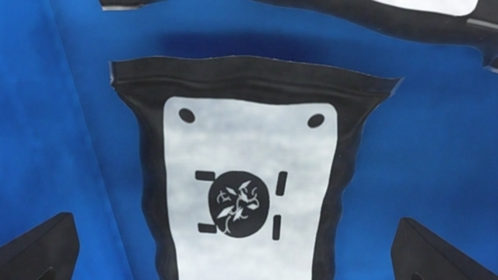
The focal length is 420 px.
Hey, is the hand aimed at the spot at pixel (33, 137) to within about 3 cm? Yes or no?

No.

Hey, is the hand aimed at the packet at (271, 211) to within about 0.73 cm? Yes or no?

No.

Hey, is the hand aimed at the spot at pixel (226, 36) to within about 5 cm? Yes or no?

Yes.

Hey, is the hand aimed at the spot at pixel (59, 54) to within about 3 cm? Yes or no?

No.

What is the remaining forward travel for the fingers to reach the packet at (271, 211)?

Approximately 2.3 cm.

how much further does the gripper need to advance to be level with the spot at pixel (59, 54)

Approximately 4.8 cm.

